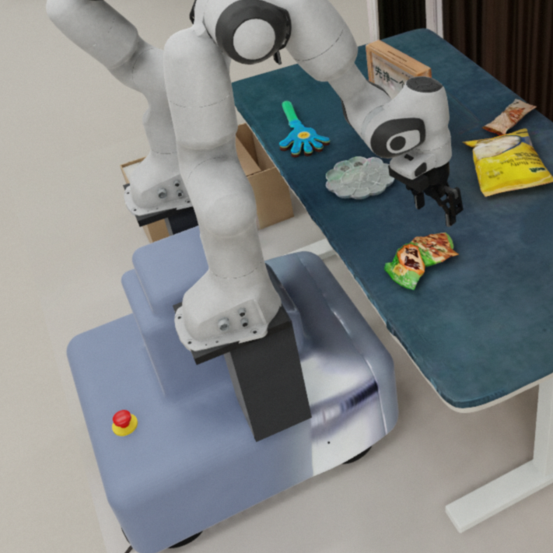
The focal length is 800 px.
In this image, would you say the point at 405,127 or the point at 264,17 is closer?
the point at 264,17

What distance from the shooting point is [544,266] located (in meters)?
1.676

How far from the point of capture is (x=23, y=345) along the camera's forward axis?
273.7cm

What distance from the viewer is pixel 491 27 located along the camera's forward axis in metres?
2.516

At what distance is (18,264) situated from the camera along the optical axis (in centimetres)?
305.3

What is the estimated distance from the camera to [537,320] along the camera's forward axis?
157.0 cm

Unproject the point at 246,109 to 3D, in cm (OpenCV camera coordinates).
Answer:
(-8.6, -49.3, 233.3)

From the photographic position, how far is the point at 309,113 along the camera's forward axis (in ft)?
7.439

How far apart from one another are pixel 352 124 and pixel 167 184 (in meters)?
0.593

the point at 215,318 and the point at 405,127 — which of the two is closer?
the point at 405,127

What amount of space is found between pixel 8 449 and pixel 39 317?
0.529 metres

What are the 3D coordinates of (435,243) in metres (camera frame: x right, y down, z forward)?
(0.354, -0.075, 1.752)

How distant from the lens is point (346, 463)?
219.7 cm

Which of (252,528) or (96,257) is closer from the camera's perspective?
(252,528)

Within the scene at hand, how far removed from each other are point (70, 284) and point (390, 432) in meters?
1.311

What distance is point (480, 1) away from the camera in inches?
98.08

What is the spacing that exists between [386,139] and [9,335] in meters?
1.757
